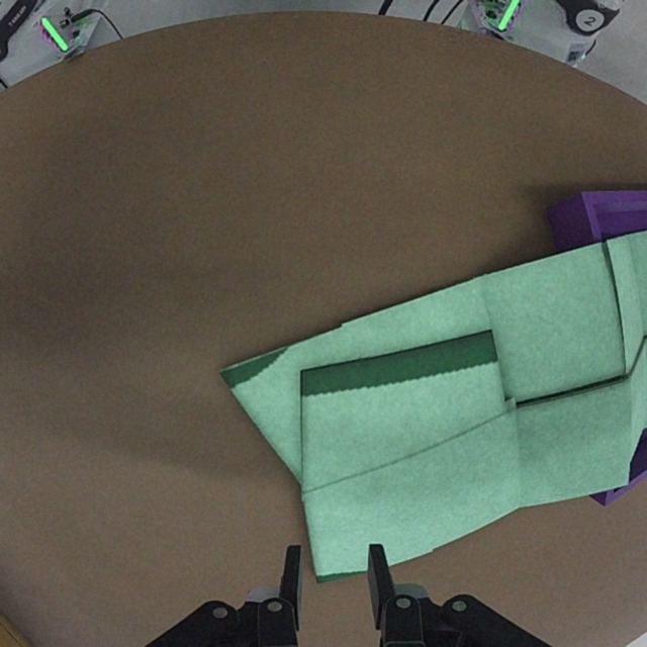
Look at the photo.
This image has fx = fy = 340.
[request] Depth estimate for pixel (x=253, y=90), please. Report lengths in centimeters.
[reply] 18.4
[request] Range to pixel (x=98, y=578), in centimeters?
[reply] 19.0
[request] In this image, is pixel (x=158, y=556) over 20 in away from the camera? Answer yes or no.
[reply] no
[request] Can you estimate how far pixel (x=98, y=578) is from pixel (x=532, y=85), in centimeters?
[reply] 55.7
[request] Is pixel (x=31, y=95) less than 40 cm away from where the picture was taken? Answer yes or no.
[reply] yes
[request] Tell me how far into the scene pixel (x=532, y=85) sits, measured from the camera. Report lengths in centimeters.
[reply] 18.6
